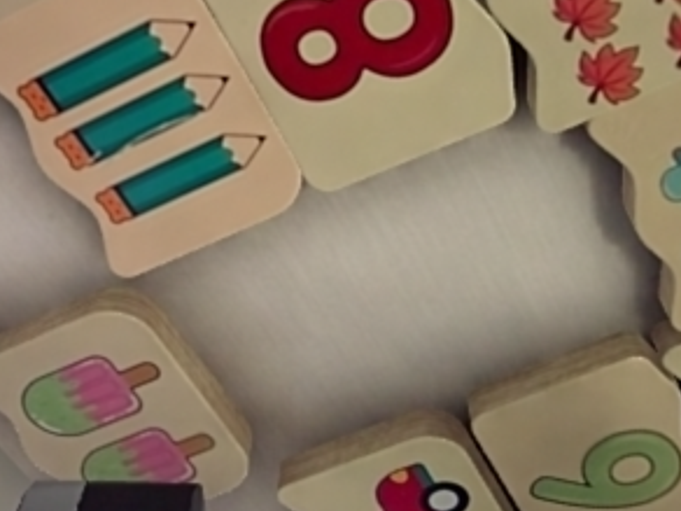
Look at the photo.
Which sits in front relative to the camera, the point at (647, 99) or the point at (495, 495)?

The point at (647, 99) is nearer.

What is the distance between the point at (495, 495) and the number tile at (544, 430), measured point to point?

~0.6 inches

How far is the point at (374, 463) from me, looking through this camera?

I'd say 5.4 inches.

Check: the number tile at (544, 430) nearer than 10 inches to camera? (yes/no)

yes

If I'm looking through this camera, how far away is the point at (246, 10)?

Roughly 4.0 inches.

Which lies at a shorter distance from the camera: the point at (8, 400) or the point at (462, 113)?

The point at (462, 113) is nearer.

